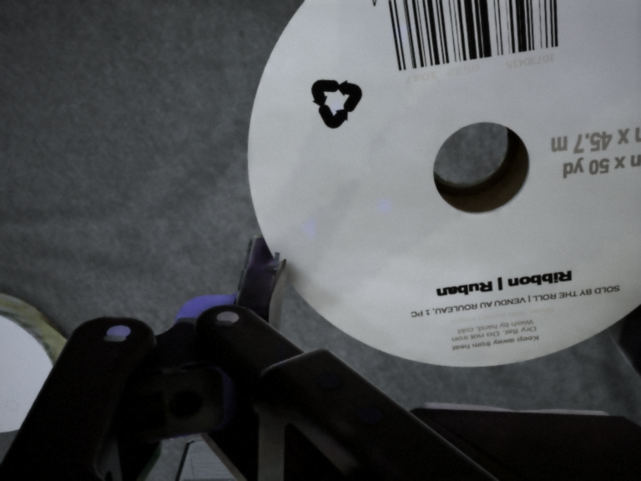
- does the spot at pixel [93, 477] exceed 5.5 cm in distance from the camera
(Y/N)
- Y
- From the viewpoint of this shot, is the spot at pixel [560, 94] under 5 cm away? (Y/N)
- N
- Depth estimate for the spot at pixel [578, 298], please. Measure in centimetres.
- Roughly 14 cm.
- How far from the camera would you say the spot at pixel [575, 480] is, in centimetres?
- The depth is 8 cm.
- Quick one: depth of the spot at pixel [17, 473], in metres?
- Somewhere near 0.08 m.
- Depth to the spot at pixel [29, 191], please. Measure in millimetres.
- Close to 313 mm.
